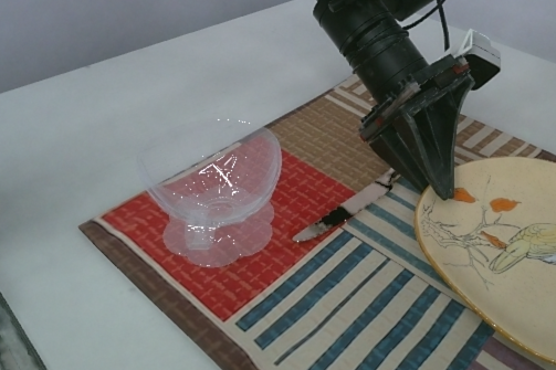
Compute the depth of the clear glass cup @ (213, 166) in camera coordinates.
Approximately 0.418 m

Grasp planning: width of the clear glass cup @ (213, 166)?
Approximately 0.093 m

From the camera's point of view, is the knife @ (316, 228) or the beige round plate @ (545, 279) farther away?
The knife

